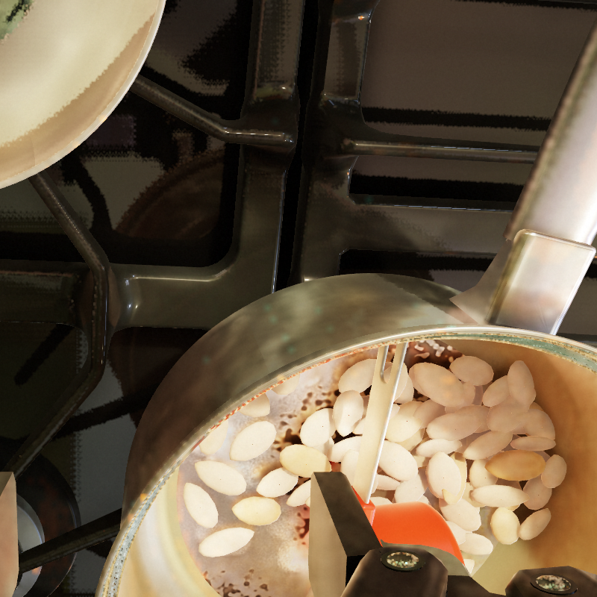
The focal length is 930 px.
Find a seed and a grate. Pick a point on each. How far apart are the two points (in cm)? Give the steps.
Seed: pixel (214, 471), depth: about 31.7 cm
Grate: pixel (355, 216), depth: about 33.0 cm
Difference in the image plane: about 10.1 cm
Depth difference = 33.0 - 31.7 = 1.3 cm
Distance = sqrt(difference in the image plane^2 + depth difference^2) = sqrt(10.1^2 + 1.3^2) = 10.2 cm
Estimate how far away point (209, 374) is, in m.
0.27
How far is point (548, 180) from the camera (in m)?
0.22
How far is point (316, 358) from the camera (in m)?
0.22
